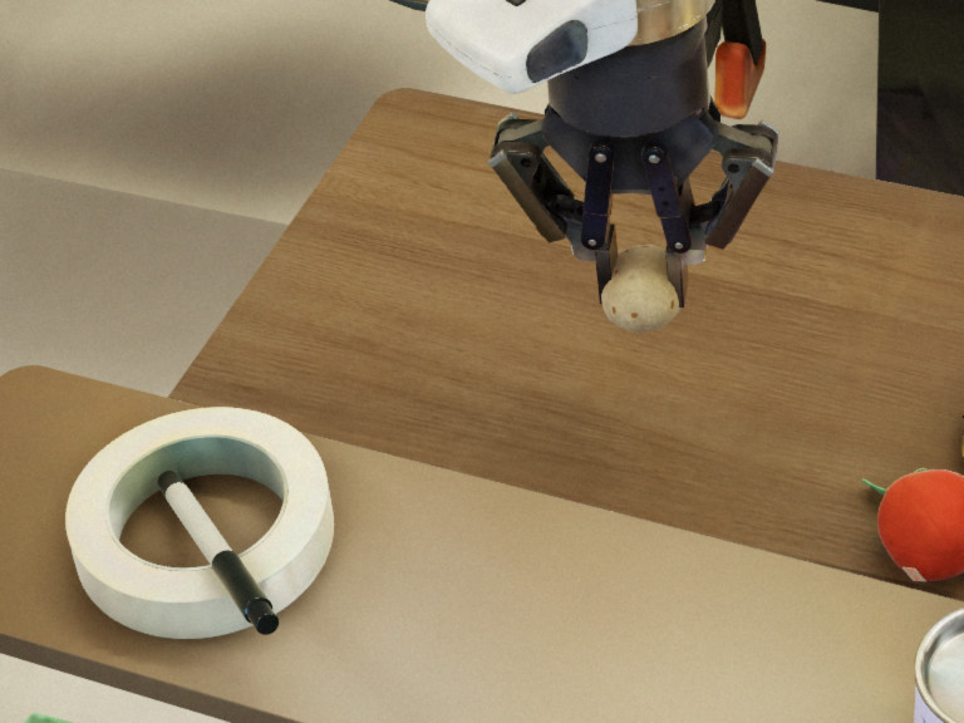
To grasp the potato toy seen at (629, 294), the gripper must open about 4 centimeters.
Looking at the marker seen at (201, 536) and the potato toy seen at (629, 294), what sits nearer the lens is the marker.
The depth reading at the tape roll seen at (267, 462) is 112 centimeters.
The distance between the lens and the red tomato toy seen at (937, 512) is 121 centimeters.
